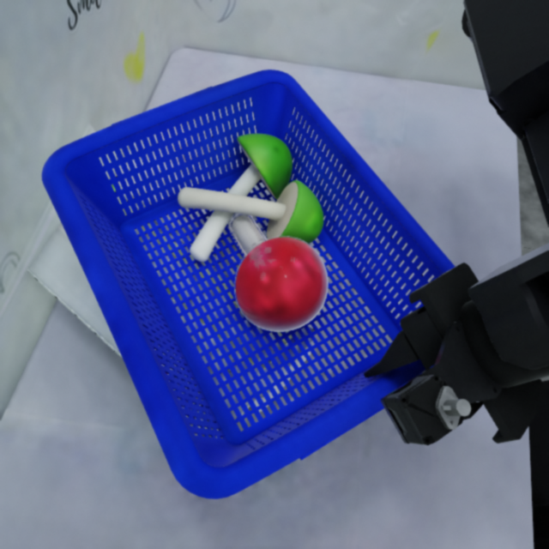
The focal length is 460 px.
please estimate depth for the point at 4,481
[centimeters] Digits only. 50.0
Check: the green mushroom located at 277,175 nearer than 30cm to camera? No.
Could you work out the distance between the red mushroom located at 277,266 and the green mushroom located at 277,175 (centimeters)? Digits only. 12.3
Of the two, the red mushroom located at 277,266 and the blue basket located at 240,455, which is closest to the camera? blue basket
What's the camera-distance offset of the point at 535,499 beyond the point at 404,502 (centimeters)? Digits only. 44.8
Kindly provide the distance between the point at 35,449 and the blue basket located at 240,455. [centimeters] Digits only. 31.3
Estimate the distance from the camera to the point at 148,437. [centimeters] Digits only. 52.5
